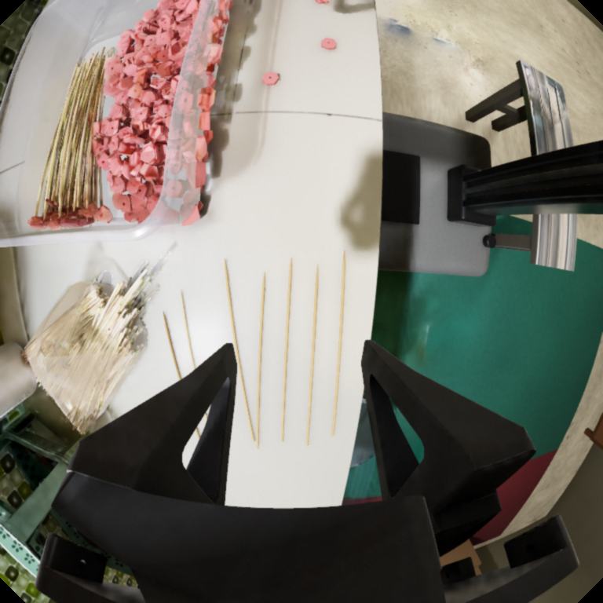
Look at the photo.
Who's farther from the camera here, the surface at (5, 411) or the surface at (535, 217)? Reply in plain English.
Between the surface at (535, 217) and the surface at (5, 411), the one that lies farther from the camera is the surface at (535, 217).
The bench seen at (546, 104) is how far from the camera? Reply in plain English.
The distance from the camera to the bench seen at (546, 104) is 46.2 cm.
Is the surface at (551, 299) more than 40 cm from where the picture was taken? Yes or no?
Yes.
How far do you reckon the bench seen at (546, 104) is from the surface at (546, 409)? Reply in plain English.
Between the bench seen at (546, 104) and the surface at (546, 409), the distance is 160.6 cm.
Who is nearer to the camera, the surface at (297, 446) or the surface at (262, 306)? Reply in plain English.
Of the two, the surface at (297, 446) and the surface at (262, 306), the one nearest the camera is the surface at (262, 306).
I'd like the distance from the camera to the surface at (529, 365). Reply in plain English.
The photo places the surface at (529, 365) at a depth of 107.4 cm.
